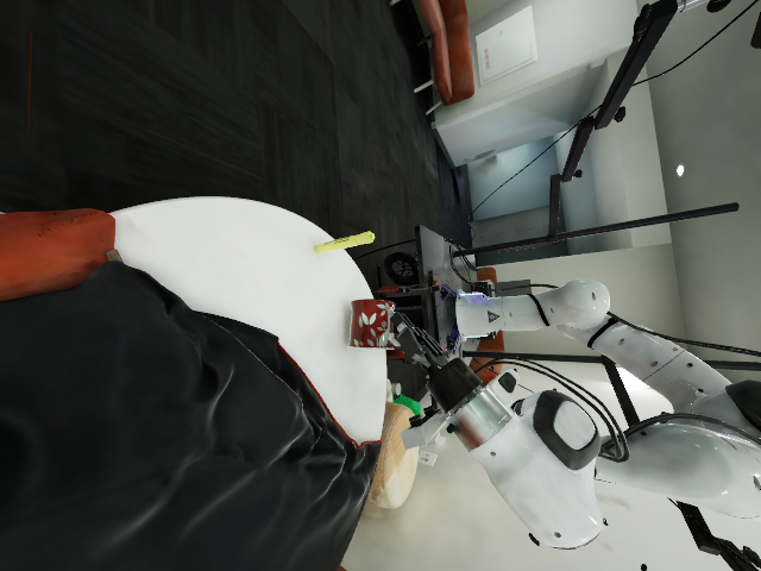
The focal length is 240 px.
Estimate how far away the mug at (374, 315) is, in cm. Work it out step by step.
Physical span ≈ 9.3 cm
Opposite edges: (373, 349), (376, 298)
Span in the image = sqrt((376 - 373)^2 + (349 - 298)^2) = 51 px
Distance from the camera = focal length * physical span / span in the image = 240 * 9.3 / 51 = 43.8 cm
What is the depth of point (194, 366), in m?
0.206
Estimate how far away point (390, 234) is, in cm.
233.9
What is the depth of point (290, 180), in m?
1.303
